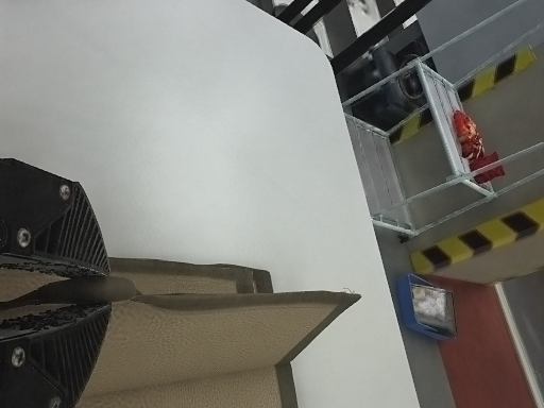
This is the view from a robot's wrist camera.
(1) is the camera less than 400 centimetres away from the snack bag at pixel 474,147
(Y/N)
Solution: Y.
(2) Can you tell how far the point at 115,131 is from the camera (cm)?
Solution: 36 centimetres.
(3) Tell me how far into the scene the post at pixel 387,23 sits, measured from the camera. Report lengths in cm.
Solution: 195 centimetres.
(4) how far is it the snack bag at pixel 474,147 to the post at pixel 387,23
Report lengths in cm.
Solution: 59 centimetres.
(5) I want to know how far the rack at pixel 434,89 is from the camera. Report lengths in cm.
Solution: 197 centimetres.
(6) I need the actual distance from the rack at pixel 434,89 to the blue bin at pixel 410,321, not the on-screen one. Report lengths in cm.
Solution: 92 centimetres.
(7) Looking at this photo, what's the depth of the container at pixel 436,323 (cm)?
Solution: 199 centimetres.
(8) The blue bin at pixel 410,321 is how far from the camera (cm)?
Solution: 194 centimetres.
